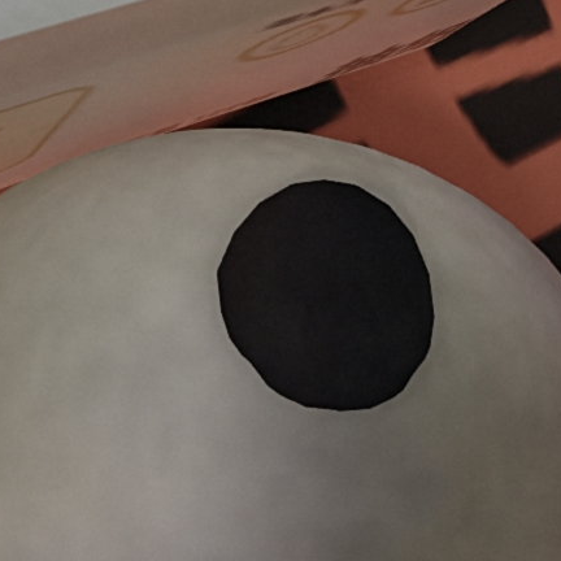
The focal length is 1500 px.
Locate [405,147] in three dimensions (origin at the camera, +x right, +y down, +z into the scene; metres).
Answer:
(0.013, -0.013, 0.152)

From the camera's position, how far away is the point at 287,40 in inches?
4.25

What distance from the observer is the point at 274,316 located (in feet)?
0.28

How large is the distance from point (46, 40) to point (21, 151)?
0.087 ft

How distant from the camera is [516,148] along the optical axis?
15.7 centimetres

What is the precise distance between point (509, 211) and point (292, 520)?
3.08 inches

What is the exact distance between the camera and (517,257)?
0.10 meters

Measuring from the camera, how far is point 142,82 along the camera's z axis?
10.2 cm

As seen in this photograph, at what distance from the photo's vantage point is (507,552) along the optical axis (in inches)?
3.52

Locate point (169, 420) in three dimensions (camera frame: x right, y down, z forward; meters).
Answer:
(-0.006, 0.008, 0.084)

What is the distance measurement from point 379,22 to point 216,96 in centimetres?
1.6

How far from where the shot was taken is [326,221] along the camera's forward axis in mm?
86

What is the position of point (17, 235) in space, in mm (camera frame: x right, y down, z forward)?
(-17, -3, 95)

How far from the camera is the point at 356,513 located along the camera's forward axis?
8.5cm

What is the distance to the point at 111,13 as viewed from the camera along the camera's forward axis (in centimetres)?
8.7
